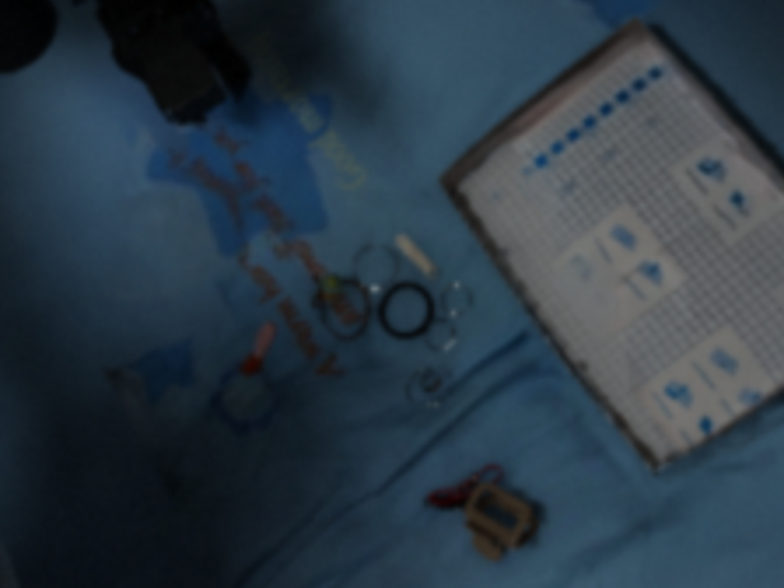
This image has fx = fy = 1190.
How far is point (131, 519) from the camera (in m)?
1.118
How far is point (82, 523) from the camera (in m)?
1.130
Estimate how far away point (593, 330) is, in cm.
108.7
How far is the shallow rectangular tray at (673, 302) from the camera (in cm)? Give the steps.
Physical size ~ 36.0 cm
Edges: (534, 94), (776, 397)
Apparent size = sqrt((776 - 534)**2 + (397 - 94)**2) = 388 px
Distance from the camera = focal length * physical size / apparent size = 1190 * 36.0 / 388 = 110.4 cm
